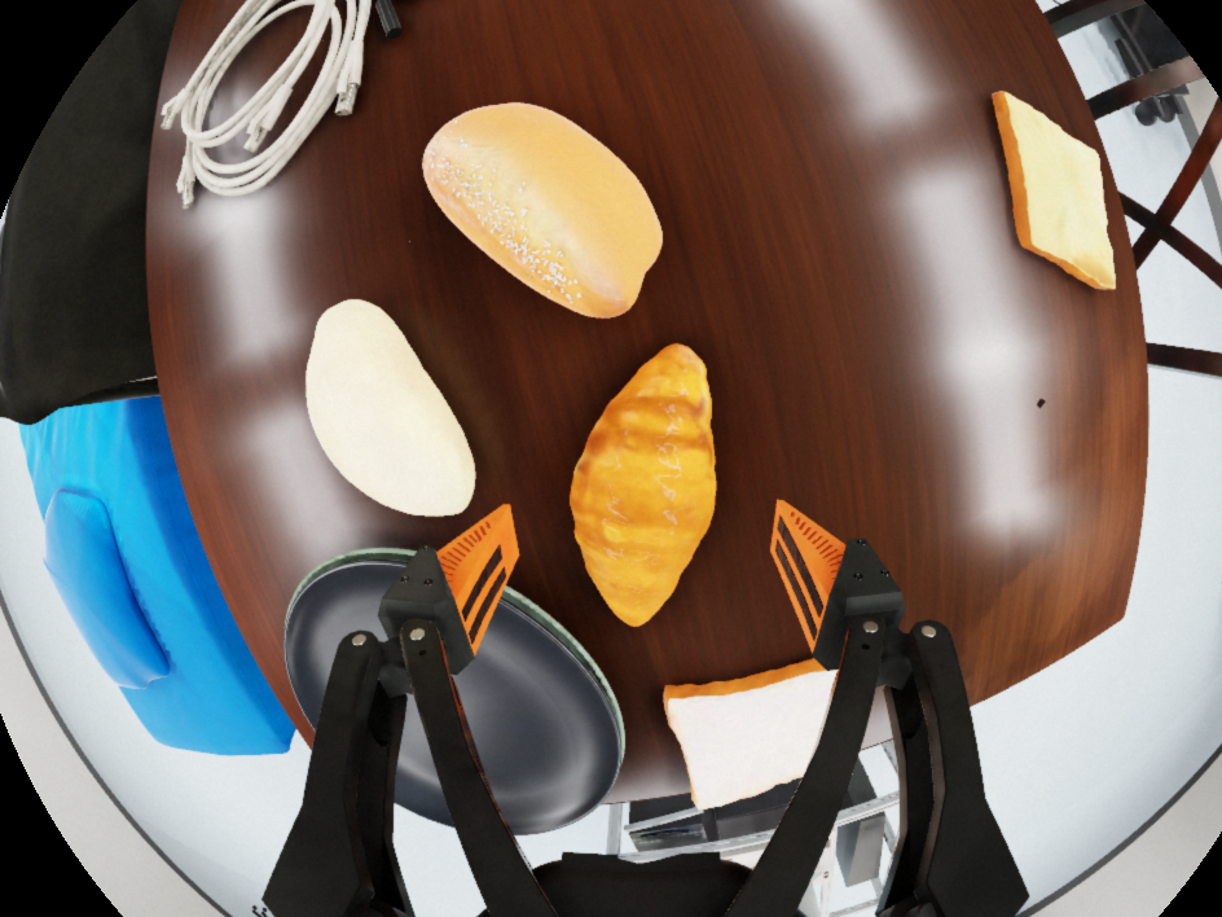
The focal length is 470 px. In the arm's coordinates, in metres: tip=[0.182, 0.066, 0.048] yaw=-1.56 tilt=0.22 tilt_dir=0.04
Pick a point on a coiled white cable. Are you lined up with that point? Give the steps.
Coiled white cable: pixel (351, 75)
Spot straight below the gripper: (644, 489)
Gap right in the picture ≈ -0.176 m
Gap up in the picture ≈ 0.269 m
Picture right, in the arm's axes = (cos(yaw), sin(yaw)) = (cos(-1.56), sin(-1.56)) = (0.011, -1.000)
Picture up, in the arm's axes = (-sin(yaw), cos(yaw)) = (1.000, 0.011)
Move = gap right * picture right + gap up * picture up = -0.176 * (0.011, -1.000) + 0.269 * (1.000, 0.011) = (0.267, 0.179) m
Goal = tip + move = (0.182, 0.066) + (0.267, 0.179) = (0.449, 0.245) m
Length of the move = sqrt(0.267^2 + 0.179^2) = 0.321 m
Lined up (within 0.02 m)? 0.321 >= 0.02, so no
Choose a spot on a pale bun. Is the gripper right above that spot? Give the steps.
Pale bun: pixel (368, 363)
Spot straight below the gripper: (644, 489)
Gap right in the picture ≈ -0.123 m
Gap up in the picture ≈ 0.075 m
Picture right, in the arm's axes = (cos(yaw), sin(yaw)) = (cos(-1.56), sin(-1.56)) = (0.011, -1.000)
Picture up, in the arm's axes = (-sin(yaw), cos(yaw)) = (1.000, 0.011)
Move = gap right * picture right + gap up * picture up = -0.123 * (0.011, -1.000) + 0.075 * (1.000, 0.011) = (0.074, 0.124) m
Goal = tip + move = (0.182, 0.066) + (0.074, 0.124) = (0.256, 0.190) m
Length of the move = sqrt(0.074^2 + 0.124^2) = 0.144 m
Lined up (within 0.02 m)? 0.144 >= 0.02, so no
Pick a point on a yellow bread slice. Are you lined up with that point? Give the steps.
Yellow bread slice: pixel (1041, 170)
Spot straight below the gripper: (644, 489)
Gap right in the picture ≈ 0.265 m
Gap up in the picture ≈ 0.209 m
Picture right, in the arm's axes = (cos(yaw), sin(yaw)) = (cos(-1.56), sin(-1.56)) = (0.011, -1.000)
Picture up, in the arm's axes = (-sin(yaw), cos(yaw)) = (1.000, 0.011)
Move = gap right * picture right + gap up * picture up = 0.265 * (0.011, -1.000) + 0.209 * (1.000, 0.011) = (0.212, -0.263) m
Goal = tip + move = (0.182, 0.066) + (0.212, -0.263) = (0.394, -0.197) m
Length of the move = sqrt(0.212^2 + (-0.263)^2) = 0.338 m
Lined up (within 0.02 m)? 0.338 >= 0.02, so no
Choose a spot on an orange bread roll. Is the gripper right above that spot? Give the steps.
Orange bread roll: pixel (549, 169)
Spot straight below the gripper: (644, 489)
Gap right in the picture ≈ -0.032 m
Gap up in the picture ≈ 0.146 m
Picture right, in the arm's axes = (cos(yaw), sin(yaw)) = (cos(-1.56), sin(-1.56)) = (0.011, -1.000)
Picture up, in the arm's axes = (-sin(yaw), cos(yaw)) = (1.000, 0.011)
Move = gap right * picture right + gap up * picture up = -0.032 * (0.011, -1.000) + 0.146 * (1.000, 0.011) = (0.146, 0.034) m
Goal = tip + move = (0.182, 0.066) + (0.146, 0.034) = (0.328, 0.100) m
Length of the move = sqrt(0.146^2 + 0.034^2) = 0.150 m
Lined up (within 0.02 m)? 0.150 >= 0.02, so no
